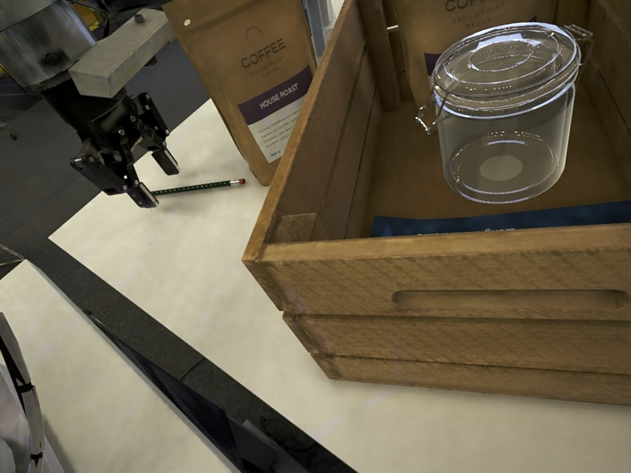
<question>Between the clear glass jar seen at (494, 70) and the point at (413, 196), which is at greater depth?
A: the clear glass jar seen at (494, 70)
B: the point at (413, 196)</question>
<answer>B</answer>
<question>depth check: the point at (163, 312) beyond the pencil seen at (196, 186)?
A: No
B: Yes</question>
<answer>A</answer>
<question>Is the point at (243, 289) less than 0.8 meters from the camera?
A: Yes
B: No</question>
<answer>A</answer>
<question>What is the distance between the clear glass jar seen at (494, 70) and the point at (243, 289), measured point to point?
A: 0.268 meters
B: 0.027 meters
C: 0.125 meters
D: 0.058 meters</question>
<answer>A</answer>
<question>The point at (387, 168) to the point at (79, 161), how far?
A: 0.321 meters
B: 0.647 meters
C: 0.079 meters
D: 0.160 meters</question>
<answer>A</answer>
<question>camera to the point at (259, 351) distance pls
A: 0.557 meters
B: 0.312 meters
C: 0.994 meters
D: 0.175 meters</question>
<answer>B</answer>
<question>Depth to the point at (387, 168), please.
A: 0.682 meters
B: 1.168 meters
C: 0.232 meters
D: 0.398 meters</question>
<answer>D</answer>
